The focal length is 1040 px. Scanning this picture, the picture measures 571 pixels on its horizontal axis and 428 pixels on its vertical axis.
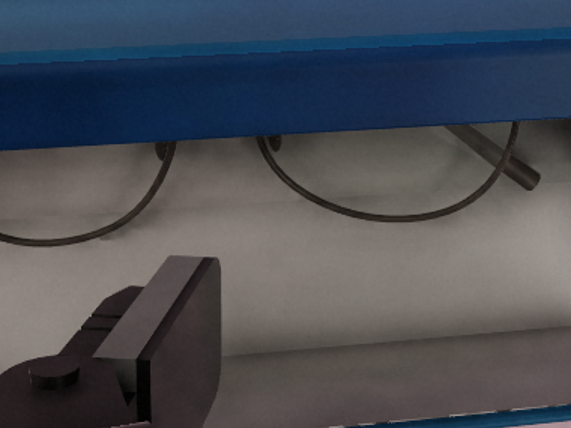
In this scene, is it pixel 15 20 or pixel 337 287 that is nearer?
pixel 15 20

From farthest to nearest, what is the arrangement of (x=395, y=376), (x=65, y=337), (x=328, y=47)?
(x=65, y=337), (x=395, y=376), (x=328, y=47)

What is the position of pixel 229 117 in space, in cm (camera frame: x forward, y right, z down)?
(18.2, -1.0, -1.7)

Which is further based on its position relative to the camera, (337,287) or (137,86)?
(337,287)

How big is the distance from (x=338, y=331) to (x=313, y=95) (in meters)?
0.065

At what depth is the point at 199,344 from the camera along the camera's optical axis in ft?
0.477

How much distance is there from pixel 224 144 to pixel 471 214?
0.056 m

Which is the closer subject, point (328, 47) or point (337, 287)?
point (328, 47)

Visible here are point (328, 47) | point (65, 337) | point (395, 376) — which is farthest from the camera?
point (65, 337)

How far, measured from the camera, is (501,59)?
0.584ft

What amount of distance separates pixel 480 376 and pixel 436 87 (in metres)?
0.055

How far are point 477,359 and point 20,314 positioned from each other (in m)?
0.095

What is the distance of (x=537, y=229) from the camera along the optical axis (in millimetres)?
228

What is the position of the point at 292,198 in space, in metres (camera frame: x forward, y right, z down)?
(0.228, 0.002, -0.003)

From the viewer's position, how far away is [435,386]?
190 mm

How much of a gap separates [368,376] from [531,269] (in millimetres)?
50

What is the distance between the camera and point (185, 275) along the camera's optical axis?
0.477 ft

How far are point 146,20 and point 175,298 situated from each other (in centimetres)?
6.8

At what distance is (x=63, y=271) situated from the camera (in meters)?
0.227

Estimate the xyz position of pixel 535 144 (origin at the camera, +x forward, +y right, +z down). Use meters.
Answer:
(0.223, 0.055, -0.015)

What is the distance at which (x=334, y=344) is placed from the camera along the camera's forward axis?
227mm

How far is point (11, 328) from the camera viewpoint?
226 mm

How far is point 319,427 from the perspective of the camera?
0.567 ft
